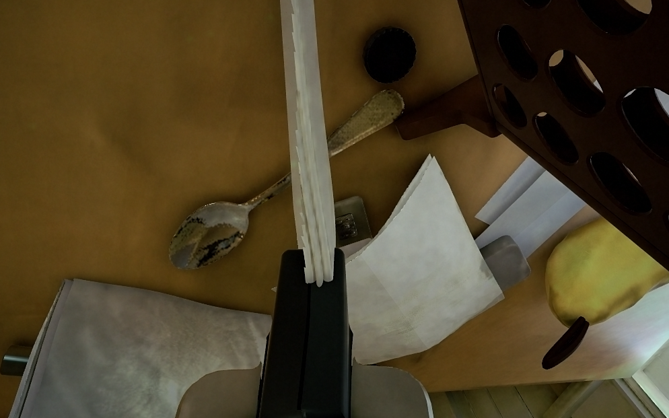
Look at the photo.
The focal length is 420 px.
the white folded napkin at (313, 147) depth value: 6.2 cm
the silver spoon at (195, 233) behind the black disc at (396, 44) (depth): 4.5 cm
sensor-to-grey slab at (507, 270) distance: 36.5 cm
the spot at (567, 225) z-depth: 38.1 cm
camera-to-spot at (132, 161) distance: 26.0 cm
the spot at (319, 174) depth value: 6.7 cm
